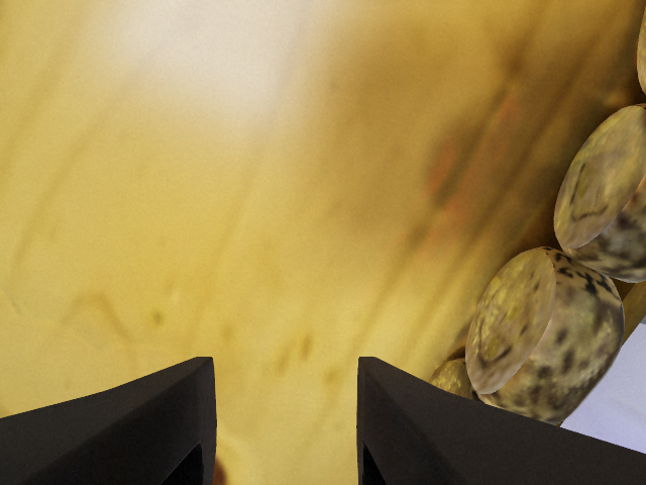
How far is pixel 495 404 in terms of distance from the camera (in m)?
0.203

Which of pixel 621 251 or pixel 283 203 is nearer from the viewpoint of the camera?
pixel 621 251

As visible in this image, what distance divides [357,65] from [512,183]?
0.176 ft

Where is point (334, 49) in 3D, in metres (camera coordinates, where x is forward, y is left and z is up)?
(0.209, -0.003, 0.051)

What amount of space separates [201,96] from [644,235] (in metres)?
0.118

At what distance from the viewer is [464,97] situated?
212mm

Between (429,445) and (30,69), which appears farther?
(30,69)

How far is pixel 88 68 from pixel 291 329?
9.5 cm

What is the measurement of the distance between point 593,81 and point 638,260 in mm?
51

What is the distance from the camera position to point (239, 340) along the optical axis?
242 millimetres

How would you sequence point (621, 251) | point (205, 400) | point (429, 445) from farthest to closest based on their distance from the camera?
point (621, 251) > point (205, 400) > point (429, 445)

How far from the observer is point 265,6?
8.13 inches

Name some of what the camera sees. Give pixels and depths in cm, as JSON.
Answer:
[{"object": "speckled sushi slice", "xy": [620, 198], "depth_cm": 18.4}]

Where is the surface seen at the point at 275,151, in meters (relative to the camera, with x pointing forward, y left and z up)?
(0.220, 0.013, 0.025)

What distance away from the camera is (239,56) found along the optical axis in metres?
0.212

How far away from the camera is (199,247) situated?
232 millimetres

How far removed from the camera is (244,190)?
0.225 metres

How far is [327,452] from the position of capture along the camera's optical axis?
25.5 centimetres
